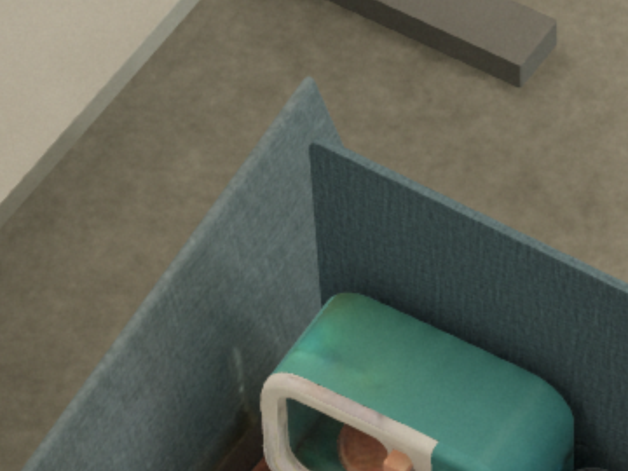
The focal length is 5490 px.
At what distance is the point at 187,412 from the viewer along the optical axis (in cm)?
427.7

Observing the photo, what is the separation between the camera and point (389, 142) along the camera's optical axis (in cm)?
536.0

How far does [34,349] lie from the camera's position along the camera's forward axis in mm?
5218

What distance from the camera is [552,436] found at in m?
4.136

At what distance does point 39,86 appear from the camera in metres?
4.471

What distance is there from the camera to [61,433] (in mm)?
4146

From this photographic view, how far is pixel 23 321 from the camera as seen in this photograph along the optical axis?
206.32 inches

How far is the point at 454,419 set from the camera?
4119 millimetres

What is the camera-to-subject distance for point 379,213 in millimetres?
4139

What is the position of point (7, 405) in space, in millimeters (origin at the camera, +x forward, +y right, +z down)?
(5177, -288, 160)
